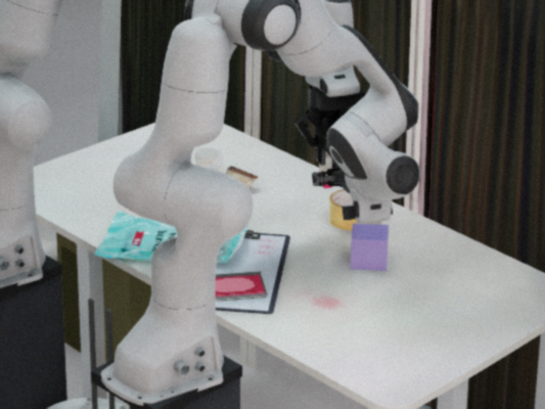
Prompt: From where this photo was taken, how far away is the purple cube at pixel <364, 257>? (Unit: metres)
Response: 3.87m

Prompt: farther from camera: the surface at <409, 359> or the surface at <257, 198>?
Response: the surface at <257, 198>

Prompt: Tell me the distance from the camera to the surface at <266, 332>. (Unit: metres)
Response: 3.68m

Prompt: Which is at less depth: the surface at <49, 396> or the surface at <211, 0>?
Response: the surface at <211, 0>

